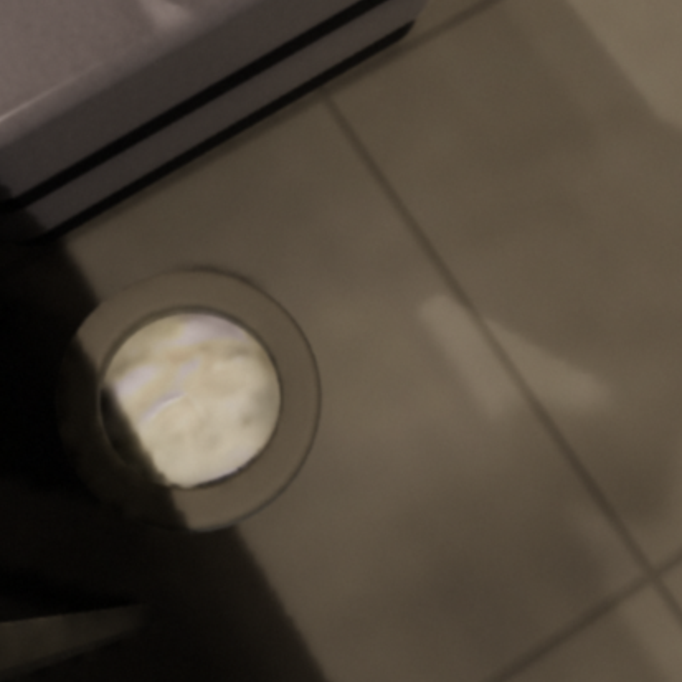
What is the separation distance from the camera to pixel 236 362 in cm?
72.2

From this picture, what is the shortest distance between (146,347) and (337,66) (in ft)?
1.455

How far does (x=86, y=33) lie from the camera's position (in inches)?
30.44

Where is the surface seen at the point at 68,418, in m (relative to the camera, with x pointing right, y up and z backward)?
(-0.191, -0.055, -0.696)

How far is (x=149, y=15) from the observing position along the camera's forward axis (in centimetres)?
78.1

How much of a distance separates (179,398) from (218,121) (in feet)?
1.174

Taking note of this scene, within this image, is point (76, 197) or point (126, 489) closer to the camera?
point (126, 489)

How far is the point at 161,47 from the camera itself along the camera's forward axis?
78.6 centimetres

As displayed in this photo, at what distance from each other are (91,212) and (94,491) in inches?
15.32

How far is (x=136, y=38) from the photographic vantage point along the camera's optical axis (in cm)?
77.7

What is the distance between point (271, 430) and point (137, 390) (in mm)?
101

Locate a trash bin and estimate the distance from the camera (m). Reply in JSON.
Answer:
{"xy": [182, 382], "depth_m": 0.709}

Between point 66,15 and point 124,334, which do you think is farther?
point 66,15

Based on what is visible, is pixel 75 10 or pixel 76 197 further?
pixel 76 197

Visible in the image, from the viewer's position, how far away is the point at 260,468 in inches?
27.48

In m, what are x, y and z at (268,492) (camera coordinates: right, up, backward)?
(-0.051, -0.105, -0.695)

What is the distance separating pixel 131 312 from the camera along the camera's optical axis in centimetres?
71.7

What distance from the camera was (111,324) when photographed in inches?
28.12
